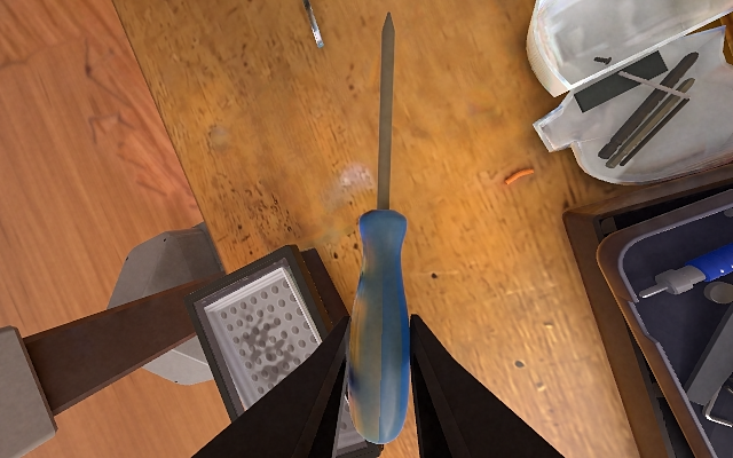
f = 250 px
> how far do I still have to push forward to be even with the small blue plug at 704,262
2.3 centimetres
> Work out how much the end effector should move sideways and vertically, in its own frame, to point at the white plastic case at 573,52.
right by 11.1 centimetres and up by 12.0 centimetres
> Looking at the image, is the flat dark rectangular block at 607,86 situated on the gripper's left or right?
right
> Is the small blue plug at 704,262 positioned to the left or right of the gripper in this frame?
right
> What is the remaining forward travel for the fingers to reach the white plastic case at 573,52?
10.2 centimetres
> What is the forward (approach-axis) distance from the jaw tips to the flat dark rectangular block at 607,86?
8.9 centimetres
